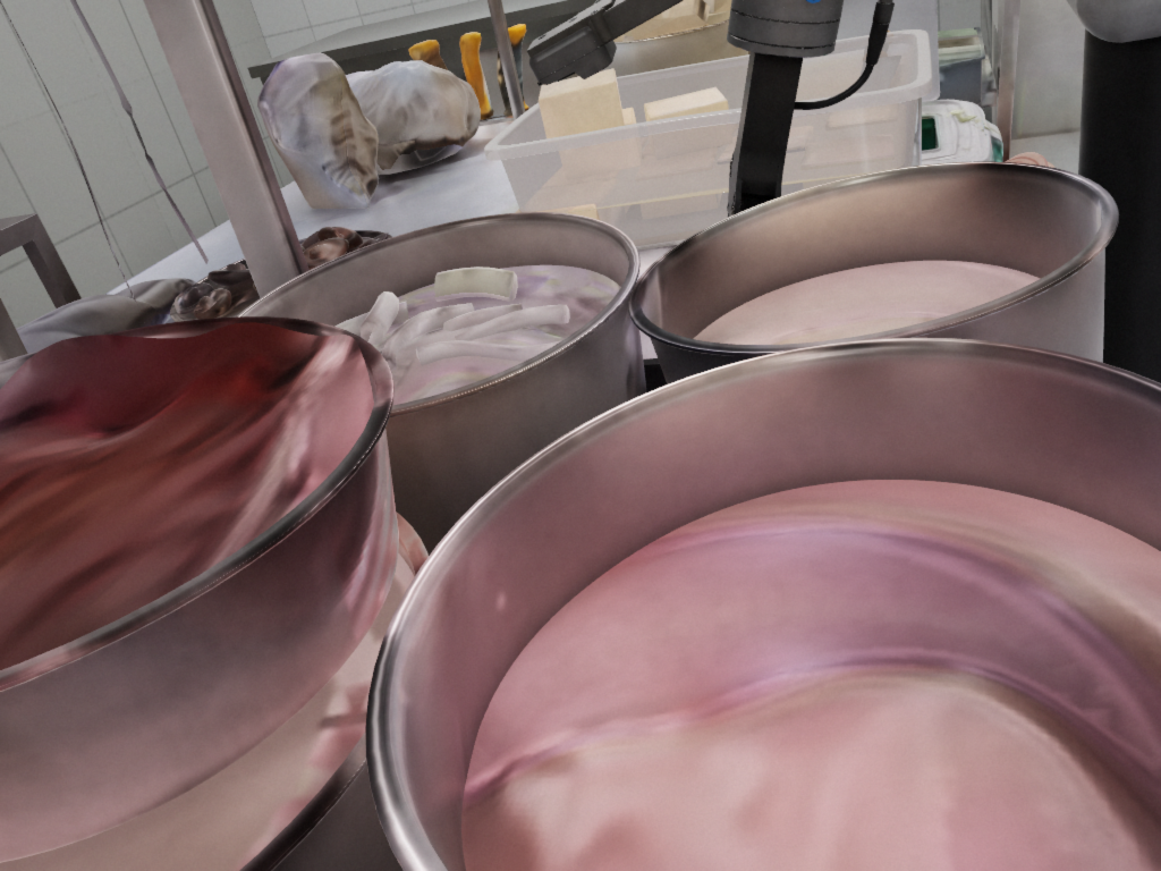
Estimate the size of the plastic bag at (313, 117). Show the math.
True span ≈ 21.7 cm
Edge pixels: (281, 60), (365, 208)
Span in the image = √((365 - 281)² + (208 - 60)²) = 170 px
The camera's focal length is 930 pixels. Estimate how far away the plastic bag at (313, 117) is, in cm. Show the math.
Distance from the camera = focal length × true span / span in the image = 930 × 21.7 / 170 = 118.7 cm
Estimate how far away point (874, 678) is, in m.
0.235
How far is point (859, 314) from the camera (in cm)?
41.3
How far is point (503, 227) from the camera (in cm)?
49.9
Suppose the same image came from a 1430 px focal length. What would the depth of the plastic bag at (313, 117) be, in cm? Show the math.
Distance from the camera = focal length × true span / span in the image = 1430 × 21.7 / 170 = 182.5 cm
